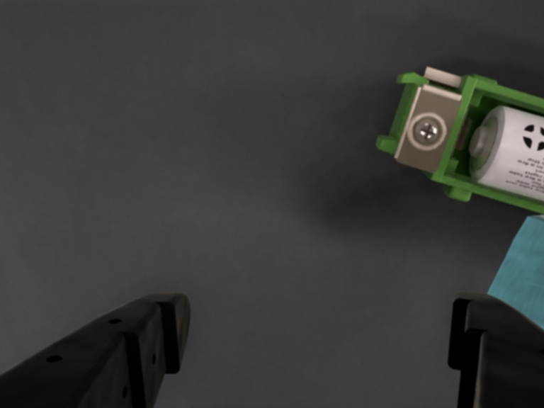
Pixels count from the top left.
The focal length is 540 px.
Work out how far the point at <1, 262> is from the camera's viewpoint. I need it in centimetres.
12.5 centimetres
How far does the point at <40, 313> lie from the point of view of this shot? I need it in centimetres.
12.6 centimetres
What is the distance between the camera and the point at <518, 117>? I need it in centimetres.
9.0 centimetres
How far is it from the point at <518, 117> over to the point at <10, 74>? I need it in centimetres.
10.0 centimetres
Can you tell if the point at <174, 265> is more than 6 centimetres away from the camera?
Yes
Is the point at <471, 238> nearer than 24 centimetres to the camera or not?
Yes
